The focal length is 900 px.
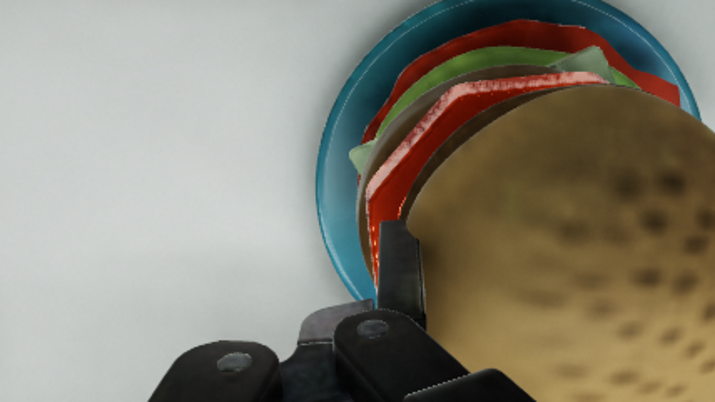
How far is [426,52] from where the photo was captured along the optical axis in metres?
0.21

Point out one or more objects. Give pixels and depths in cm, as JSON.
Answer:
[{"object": "red slice", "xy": [451, 109], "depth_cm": 16.7}]

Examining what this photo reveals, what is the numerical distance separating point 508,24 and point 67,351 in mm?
146

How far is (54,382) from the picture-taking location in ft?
0.83

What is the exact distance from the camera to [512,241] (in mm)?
143

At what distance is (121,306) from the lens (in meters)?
0.24

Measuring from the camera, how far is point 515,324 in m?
0.15

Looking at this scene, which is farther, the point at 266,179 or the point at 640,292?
the point at 266,179

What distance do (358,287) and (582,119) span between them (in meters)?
0.10

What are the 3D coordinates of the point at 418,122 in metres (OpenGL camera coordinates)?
(0.013, 0.016, -0.185)

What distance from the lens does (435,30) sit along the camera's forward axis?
210mm

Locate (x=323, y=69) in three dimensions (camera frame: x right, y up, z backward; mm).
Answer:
(-8, 33, -223)

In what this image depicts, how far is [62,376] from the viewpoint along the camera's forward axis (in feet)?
0.82

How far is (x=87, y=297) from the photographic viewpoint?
0.24 meters

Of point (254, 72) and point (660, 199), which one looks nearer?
point (660, 199)

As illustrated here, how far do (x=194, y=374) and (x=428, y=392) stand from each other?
0.105 ft

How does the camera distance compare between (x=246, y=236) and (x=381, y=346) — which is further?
(x=246, y=236)

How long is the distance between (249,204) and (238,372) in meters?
0.12
